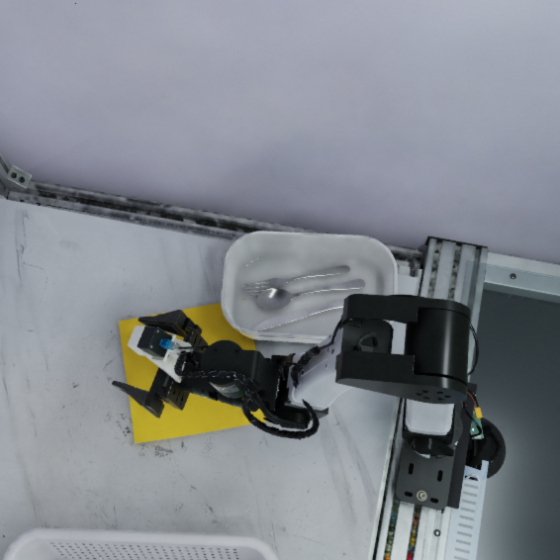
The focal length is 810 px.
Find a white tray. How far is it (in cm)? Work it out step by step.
Pixel: (254, 255)
Edge pixels: (221, 284), (397, 292)
Apparent size = √((397 − 221)² + (292 − 284)²) = 176 px
True size ≈ 25.9 cm
Depth = focal length × true size / apparent size = 810 × 25.9 / 176 = 119.2 cm
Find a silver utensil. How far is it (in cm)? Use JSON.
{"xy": [291, 316], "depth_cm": 124.1}
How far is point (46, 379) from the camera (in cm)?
125.0
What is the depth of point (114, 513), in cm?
116.4
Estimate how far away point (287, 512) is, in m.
1.139
